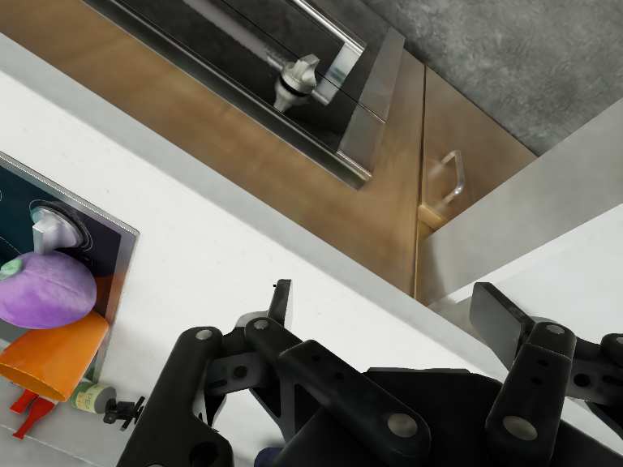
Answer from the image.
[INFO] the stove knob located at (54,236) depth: 25.9 cm.
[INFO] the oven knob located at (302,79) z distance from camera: 32.9 cm.
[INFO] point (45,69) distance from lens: 20.3 cm.
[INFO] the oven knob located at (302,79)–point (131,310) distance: 30.1 cm.
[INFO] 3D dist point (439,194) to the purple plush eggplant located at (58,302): 42.1 cm.
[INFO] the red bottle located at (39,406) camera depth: 54.1 cm.
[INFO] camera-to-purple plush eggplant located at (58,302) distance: 25.2 cm.
